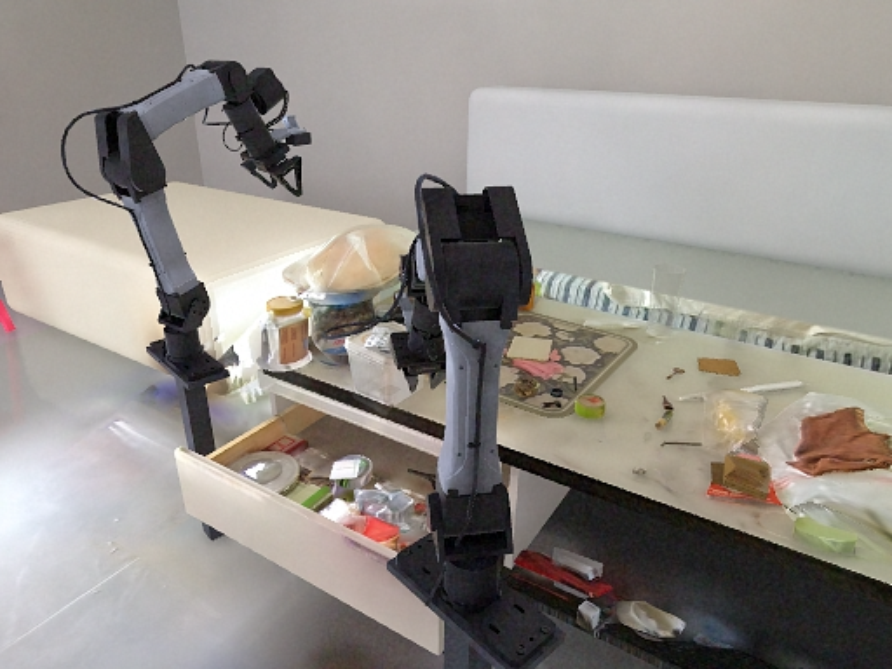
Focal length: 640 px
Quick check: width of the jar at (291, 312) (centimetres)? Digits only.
8.6
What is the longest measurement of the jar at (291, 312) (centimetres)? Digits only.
14.3
